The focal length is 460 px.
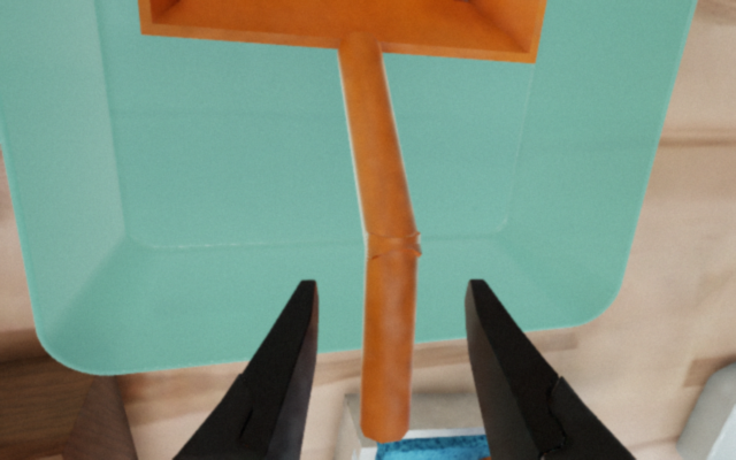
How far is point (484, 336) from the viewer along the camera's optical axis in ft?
0.35

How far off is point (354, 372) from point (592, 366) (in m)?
0.15

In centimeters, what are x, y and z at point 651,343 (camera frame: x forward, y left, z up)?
(28.6, -17.5, -7.0)

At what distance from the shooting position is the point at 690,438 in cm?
31.9

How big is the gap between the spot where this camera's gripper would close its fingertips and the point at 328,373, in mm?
119

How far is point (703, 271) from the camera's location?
0.27 meters

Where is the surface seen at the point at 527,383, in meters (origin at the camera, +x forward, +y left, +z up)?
(0.094, -0.032, -0.031)

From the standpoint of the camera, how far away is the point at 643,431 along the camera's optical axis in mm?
317

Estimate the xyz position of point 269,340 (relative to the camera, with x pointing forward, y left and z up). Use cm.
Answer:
(10.4, 2.2, -2.5)

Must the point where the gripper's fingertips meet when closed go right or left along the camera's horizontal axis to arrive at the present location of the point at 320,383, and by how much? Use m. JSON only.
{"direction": "left", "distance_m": 0.030}

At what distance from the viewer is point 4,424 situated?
0.16 metres

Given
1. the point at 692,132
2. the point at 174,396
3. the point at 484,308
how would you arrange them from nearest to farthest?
1. the point at 484,308
2. the point at 174,396
3. the point at 692,132

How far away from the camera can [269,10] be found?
0.494 feet

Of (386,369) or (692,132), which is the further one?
(692,132)

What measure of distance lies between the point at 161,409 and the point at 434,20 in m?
0.20

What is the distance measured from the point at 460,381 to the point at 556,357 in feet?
0.20

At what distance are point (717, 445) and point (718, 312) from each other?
0.09m

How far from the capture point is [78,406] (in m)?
0.16

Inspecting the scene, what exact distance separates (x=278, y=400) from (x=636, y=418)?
30.8 centimetres

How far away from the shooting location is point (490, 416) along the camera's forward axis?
109 millimetres

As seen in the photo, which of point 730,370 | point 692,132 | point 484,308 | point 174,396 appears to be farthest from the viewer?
point 730,370

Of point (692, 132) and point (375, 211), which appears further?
point (692, 132)

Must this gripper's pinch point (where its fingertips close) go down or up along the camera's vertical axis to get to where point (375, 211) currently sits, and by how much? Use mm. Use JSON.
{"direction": "up", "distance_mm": 22}

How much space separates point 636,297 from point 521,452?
0.711 feet

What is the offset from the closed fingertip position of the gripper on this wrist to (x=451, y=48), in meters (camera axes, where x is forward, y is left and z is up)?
(0.032, -0.023, 0.080)

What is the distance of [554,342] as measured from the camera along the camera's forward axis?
10.40 inches

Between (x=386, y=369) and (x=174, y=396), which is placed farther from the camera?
(x=174, y=396)
